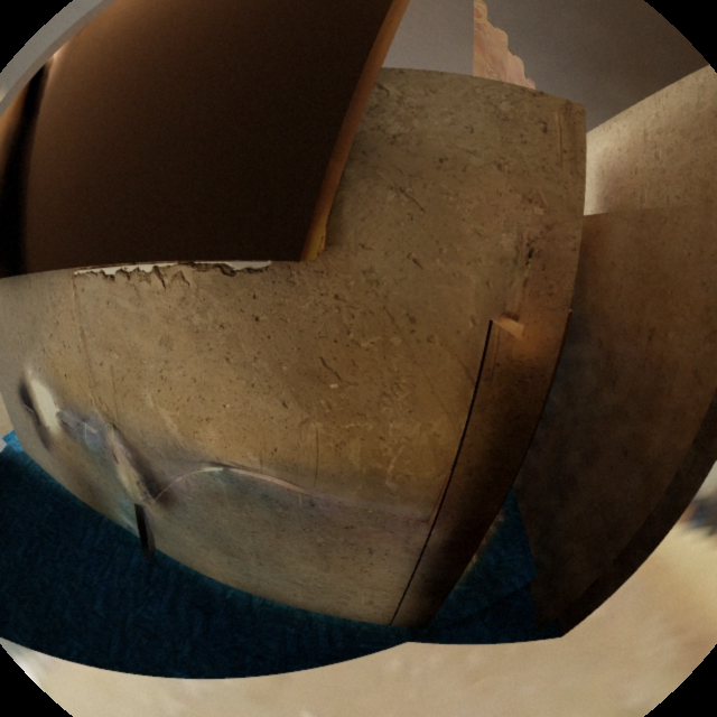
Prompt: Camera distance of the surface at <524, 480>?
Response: 63.8 in

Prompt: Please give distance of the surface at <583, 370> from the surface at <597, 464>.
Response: 17.8 in

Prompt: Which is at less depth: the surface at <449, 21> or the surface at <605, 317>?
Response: the surface at <449, 21>

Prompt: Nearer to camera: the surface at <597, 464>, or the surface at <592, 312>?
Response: the surface at <597, 464>

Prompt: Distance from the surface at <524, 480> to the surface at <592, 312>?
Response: 41.4 in

